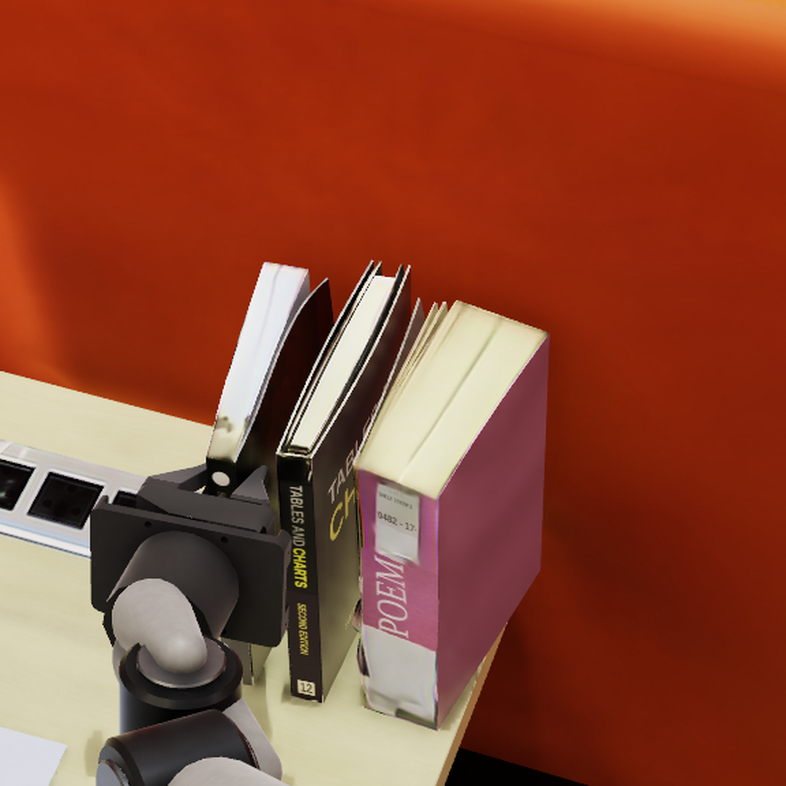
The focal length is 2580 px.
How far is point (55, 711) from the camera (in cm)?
146.4
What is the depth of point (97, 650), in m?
1.491
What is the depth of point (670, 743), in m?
1.666
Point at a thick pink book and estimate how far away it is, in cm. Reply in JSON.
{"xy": [433, 440], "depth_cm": 132.2}
